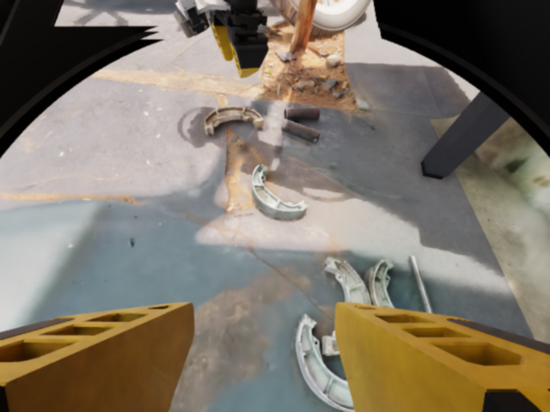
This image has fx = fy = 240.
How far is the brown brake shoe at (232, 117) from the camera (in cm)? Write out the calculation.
Actual span ≈ 11.9 cm
Edge pixels: (204, 122), (259, 114)
Span in the image = sqrt((259 - 204)^2 + (122 - 114)^2) = 56 px
Depth = focal length * actual span / span in the image = 240 * 11.9 / 56 = 51.0 cm
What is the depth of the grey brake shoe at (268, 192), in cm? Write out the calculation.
Actual span ≈ 10.6 cm
Edge pixels: (251, 177), (296, 217)
Span in the image = sqrt((296 - 251)^2 + (217 - 177)^2) = 60 px
Depth = focal length * actual span / span in the image = 240 * 10.6 / 60 = 42.4 cm
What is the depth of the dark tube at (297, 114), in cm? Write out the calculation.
Actual span ≈ 8.0 cm
Edge pixels: (284, 114), (319, 114)
Span in the image = 319 - 284 = 35 px
Depth = focal length * actual span / span in the image = 240 * 8.0 / 35 = 54.9 cm
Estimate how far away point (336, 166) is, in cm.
48.8
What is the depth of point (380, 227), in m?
0.415
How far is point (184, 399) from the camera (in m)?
0.267
